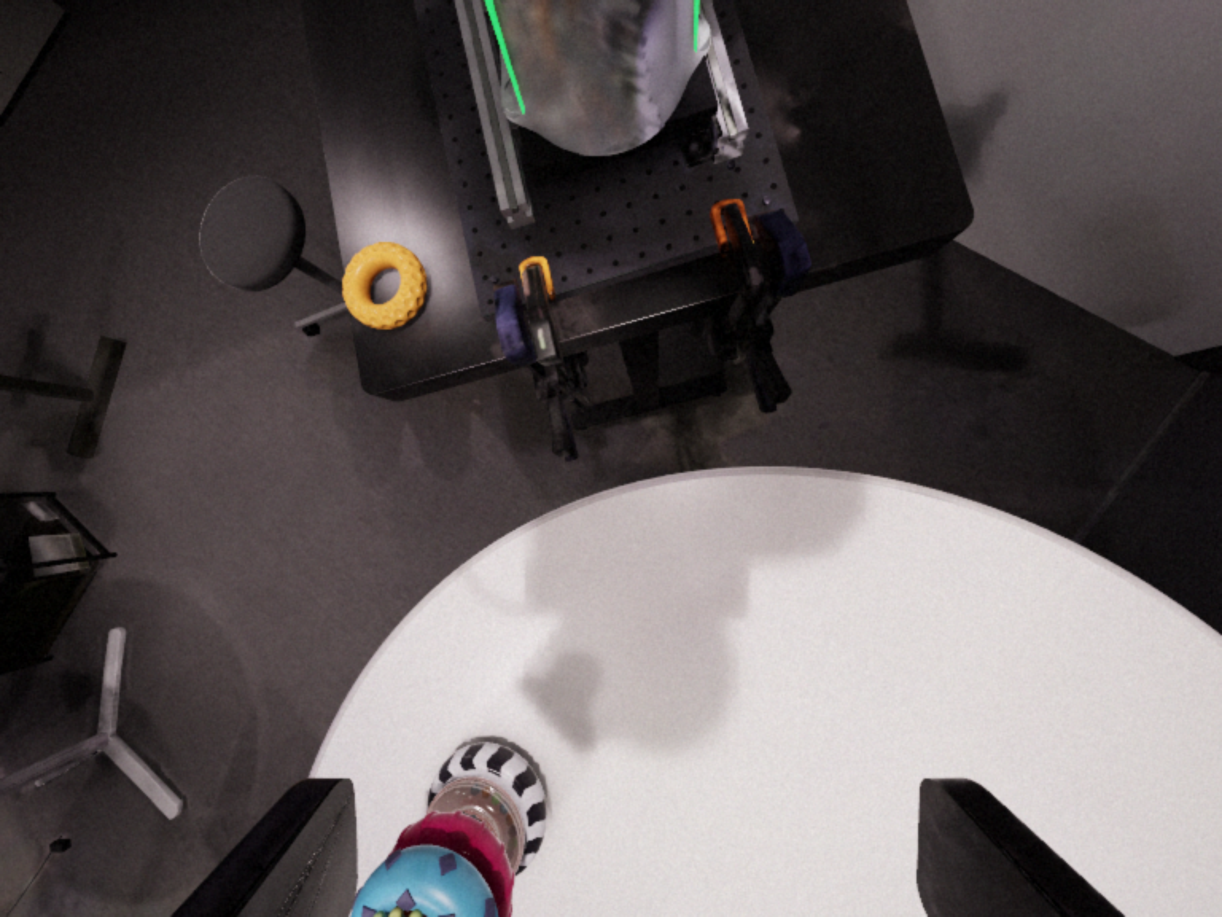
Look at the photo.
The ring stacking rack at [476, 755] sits 30 cm from the camera.
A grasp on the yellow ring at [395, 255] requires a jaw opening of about 9 cm.
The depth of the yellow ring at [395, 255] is 36 cm.
